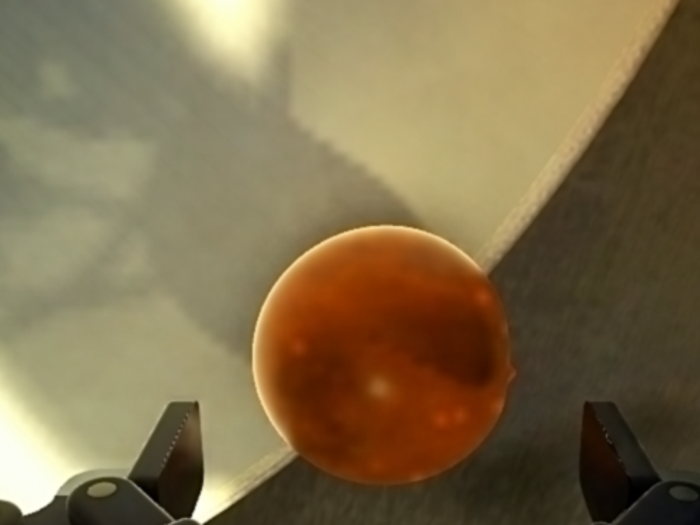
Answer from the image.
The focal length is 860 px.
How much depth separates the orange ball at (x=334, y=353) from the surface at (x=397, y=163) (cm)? approximately 5.4 centimeters
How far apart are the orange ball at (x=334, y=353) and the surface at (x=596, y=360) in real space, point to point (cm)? approximately 128.1 centimeters
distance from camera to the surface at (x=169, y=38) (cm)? approximately 25.5 centimeters
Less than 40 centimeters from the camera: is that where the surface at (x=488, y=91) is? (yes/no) yes
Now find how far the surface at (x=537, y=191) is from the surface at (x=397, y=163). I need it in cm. approximately 4.4 centimeters
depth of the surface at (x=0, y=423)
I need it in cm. approximately 29.3 centimeters
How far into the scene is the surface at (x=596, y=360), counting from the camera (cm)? approximately 141.3 centimeters
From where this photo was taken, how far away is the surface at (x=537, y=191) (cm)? approximately 26.3 centimeters
